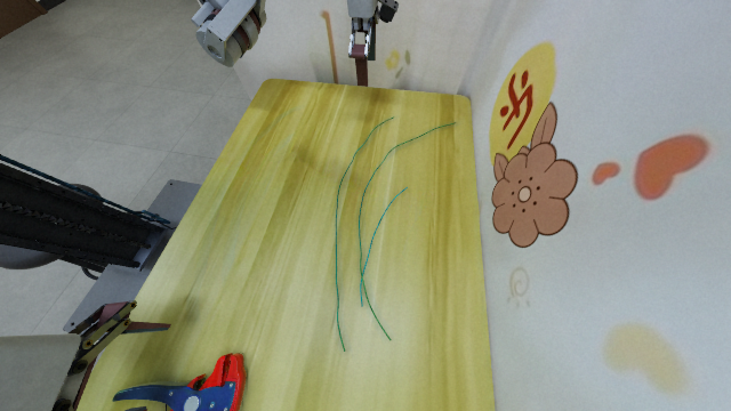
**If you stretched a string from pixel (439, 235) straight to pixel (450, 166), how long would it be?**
17.4 cm

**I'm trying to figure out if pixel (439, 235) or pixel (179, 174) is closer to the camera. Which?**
Pixel (439, 235)

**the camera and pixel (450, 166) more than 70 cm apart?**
No

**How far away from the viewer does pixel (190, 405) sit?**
28.5 cm

